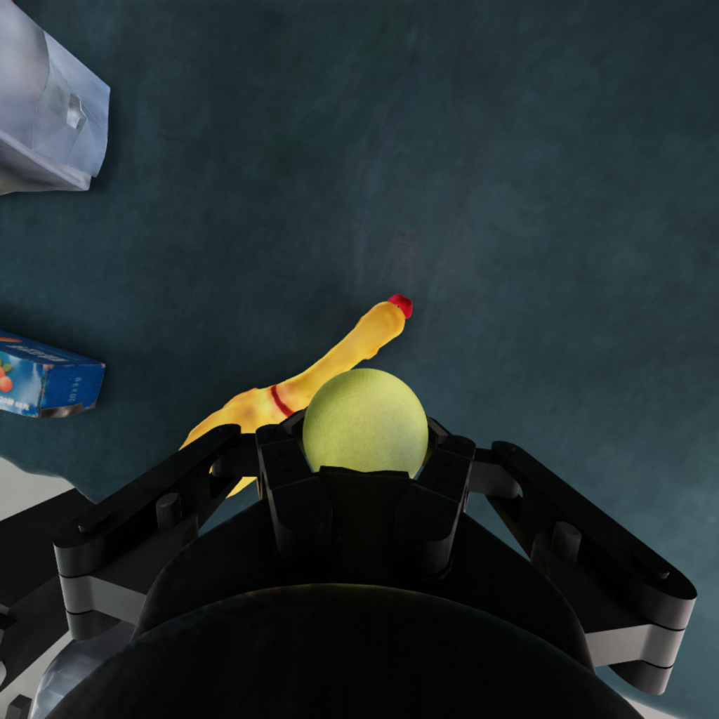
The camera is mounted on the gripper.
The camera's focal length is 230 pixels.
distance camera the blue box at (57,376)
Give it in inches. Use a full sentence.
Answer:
From the viewpoint of this photo, the blue box at (57,376) is 8.3 inches away.
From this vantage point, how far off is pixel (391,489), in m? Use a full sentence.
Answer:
Measured from the camera, pixel (391,489) is 0.070 meters away.
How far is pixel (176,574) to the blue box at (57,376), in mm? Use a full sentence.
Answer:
The distance from pixel (176,574) to the blue box at (57,376) is 295 millimeters.
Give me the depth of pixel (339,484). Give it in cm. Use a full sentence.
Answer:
The distance between the lens and pixel (339,484) is 7.1 centimeters.
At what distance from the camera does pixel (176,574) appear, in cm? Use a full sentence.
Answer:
In this image, the depth of pixel (176,574) is roughly 4.4 centimeters.
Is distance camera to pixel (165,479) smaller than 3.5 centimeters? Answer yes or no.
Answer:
no
